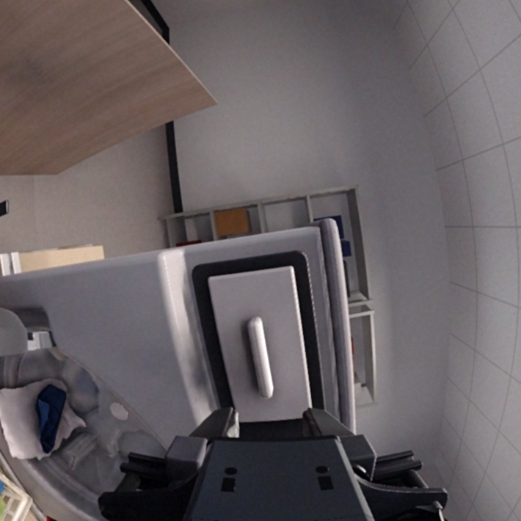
How far ahead of the fingertips is point (236, 362), measured along the gripper's pointing direction in inches?
2.1 inches.
Suppose you drive the end effector forward by 4 inches. Would you still come up short of the dark blue clothes at (48, 399)? True or false?
True.
From the gripper's perspective, how far above or below its aim is the dark blue clothes at (48, 399) in inches?
4.4 inches down.
What is the depth gap between the gripper fingertips and point (43, 359), along the approach direction only in inches?
6.1 inches.
Up or down in my own frame, to aim at point (236, 362)?
Up.
The dark blue clothes at (48, 399), left of the hand or right of it?
Left.
Do you need to move left to be aligned with point (43, 359)? True or false?
True.
